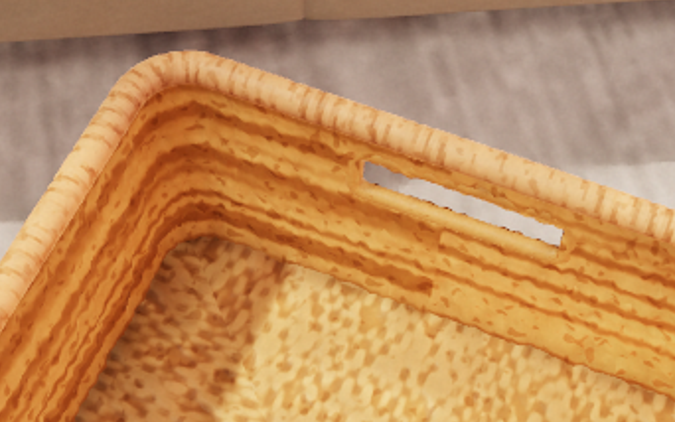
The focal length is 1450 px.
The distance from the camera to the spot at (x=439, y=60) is 76.2 centimetres.
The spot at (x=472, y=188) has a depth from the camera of 58.9 centimetres.
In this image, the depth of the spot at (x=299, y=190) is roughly 63.5 centimetres.
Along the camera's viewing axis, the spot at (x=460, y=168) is 57.6 centimetres out.
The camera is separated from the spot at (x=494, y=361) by 65.4 centimetres.
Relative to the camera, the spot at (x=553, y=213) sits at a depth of 58.1 centimetres.
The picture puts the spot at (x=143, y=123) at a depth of 60.8 centimetres.
